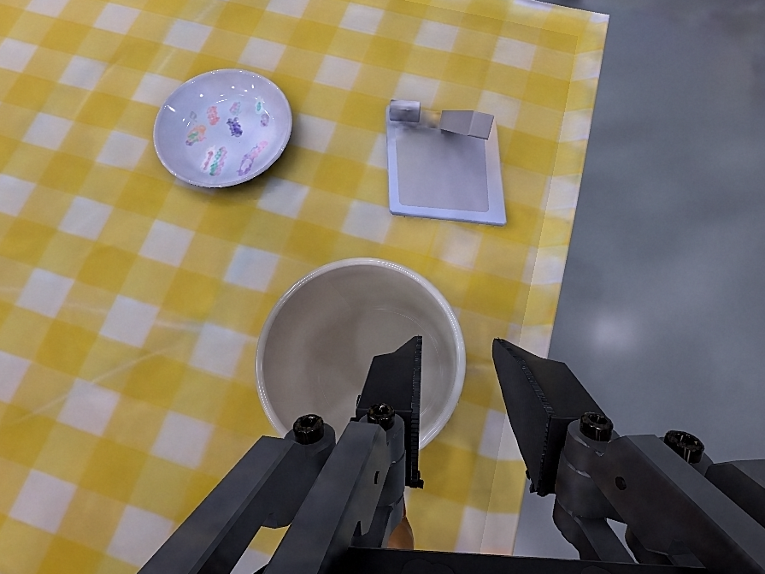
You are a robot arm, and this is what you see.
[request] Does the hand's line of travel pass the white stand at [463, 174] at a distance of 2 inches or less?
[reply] no
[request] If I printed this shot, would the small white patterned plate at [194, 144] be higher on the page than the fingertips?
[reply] Yes.
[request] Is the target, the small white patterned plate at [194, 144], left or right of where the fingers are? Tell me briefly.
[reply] Confirmed: left.
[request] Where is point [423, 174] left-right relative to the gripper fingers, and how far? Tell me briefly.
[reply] Looks like 0.6 inches to the left.
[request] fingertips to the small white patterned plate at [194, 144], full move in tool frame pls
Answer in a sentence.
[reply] Shift 6.9 inches to the left, 3.6 inches up and 5.3 inches forward.
